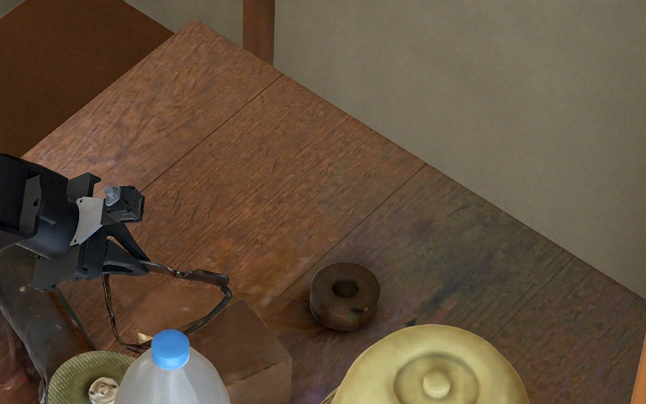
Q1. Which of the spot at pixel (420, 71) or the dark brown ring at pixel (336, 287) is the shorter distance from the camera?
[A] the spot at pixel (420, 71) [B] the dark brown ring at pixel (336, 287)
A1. B

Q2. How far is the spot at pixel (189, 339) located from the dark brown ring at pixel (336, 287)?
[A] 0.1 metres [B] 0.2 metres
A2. B

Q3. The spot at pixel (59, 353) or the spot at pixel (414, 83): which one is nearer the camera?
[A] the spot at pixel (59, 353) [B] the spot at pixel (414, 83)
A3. A

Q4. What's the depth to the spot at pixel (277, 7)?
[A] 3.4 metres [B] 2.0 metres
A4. A

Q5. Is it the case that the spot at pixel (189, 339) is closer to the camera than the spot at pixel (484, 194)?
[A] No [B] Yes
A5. B

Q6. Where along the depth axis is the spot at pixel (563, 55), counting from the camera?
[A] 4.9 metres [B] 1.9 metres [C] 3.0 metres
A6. C

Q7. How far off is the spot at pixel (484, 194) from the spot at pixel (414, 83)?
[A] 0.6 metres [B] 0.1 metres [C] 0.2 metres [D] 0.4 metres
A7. C

